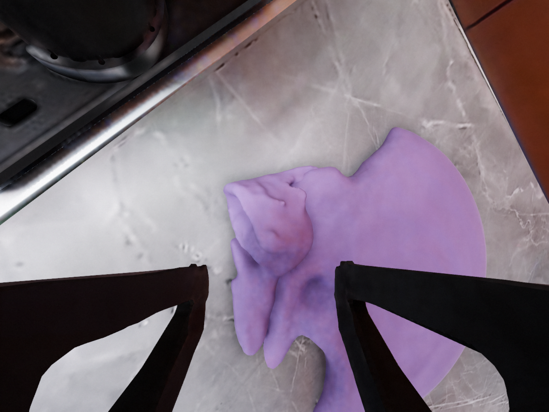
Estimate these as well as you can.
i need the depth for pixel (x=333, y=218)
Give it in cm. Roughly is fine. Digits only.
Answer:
13
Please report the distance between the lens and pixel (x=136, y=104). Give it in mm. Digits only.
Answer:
121
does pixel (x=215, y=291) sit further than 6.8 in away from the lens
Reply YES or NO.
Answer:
NO.
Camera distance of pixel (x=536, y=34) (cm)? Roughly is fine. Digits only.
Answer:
21
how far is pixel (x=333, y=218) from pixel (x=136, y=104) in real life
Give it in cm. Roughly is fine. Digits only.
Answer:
13
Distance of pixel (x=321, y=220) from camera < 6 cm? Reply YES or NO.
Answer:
NO.
